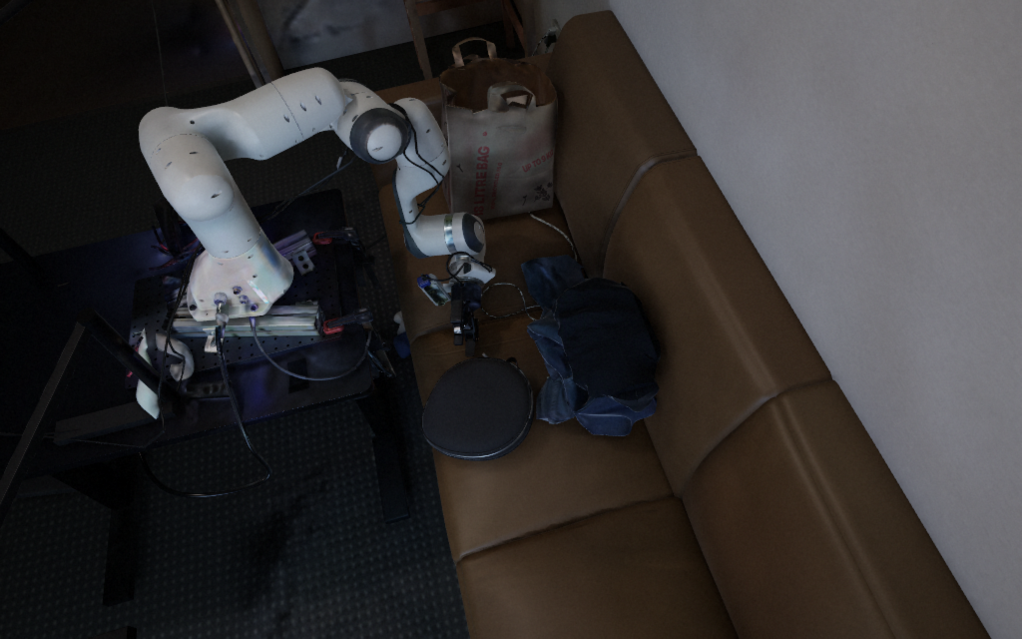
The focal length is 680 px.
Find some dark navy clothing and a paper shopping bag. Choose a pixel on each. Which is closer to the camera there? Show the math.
Dark navy clothing: at (590, 339), depth ≈ 138.5 cm
Paper shopping bag: at (494, 189), depth ≈ 183.5 cm
Comparison: 138.5 < 183.5
Closer to the camera: dark navy clothing
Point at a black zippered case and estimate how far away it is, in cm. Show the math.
Location: (500, 418)
Edge pixels: (428, 399), (533, 416)
Size in the image = √((533 - 428)² + (416 - 399)²) = 106 px
Physical size ≈ 24.0 cm
Depth = focal length × physical size / size in the image = 680 × 24.0 / 106 = 154.0 cm
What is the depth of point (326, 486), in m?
2.042
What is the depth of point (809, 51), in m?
0.997
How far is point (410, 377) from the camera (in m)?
2.228
